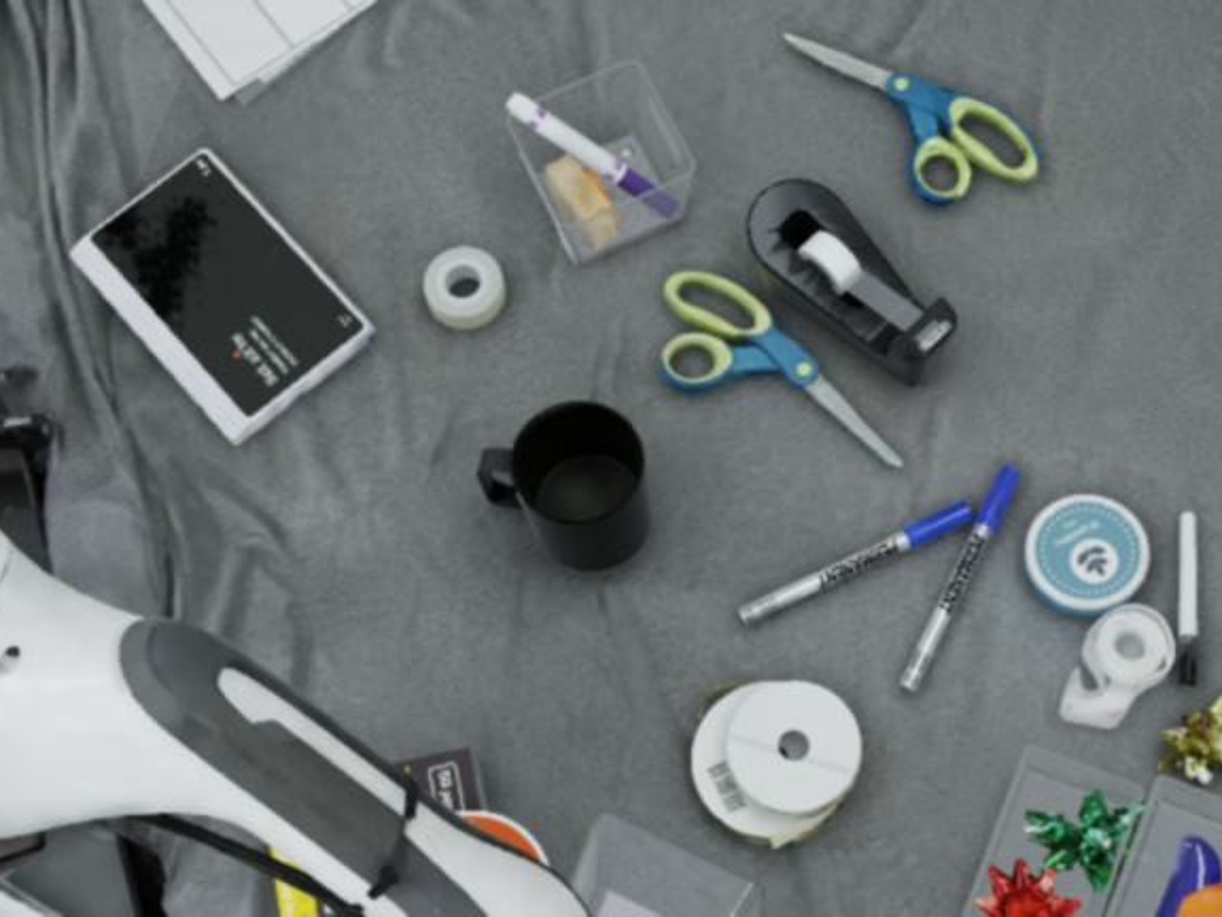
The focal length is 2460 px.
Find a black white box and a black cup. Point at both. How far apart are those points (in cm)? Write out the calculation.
Black white box: at (155, 262), depth ≈ 169.1 cm
Black cup: at (556, 451), depth ≈ 158.5 cm
Gap across the image ≈ 31.0 cm
Depth gap = 169.1 - 158.5 = 10.6 cm
Straight-line distance = √(gap across the image² + depth gap²) = √(31.0² + 10.6²) = 32.8 cm
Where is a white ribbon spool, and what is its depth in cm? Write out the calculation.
Location: (828, 733)
Edge pixels: (794, 681), (794, 814)
Size in pixels = 814 - 681 = 133 px
Real size ≈ 8.3 cm
Distance from the camera = focal length · real size / size in pixels = 2460 · 8.3 / 133 = 153.5 cm
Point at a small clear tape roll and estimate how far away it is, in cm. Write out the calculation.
Location: (1133, 646)
Edge pixels: (1098, 727), (1146, 607)
Size in pixels = √((1146 - 1098)² + (727 - 607)²) = 129 px
Real size ≈ 8.4 cm
Distance from the camera = focal length · real size / size in pixels = 2460 · 8.4 / 129 = 160.2 cm
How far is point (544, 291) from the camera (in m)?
1.684
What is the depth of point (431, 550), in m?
1.620
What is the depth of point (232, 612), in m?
1.603
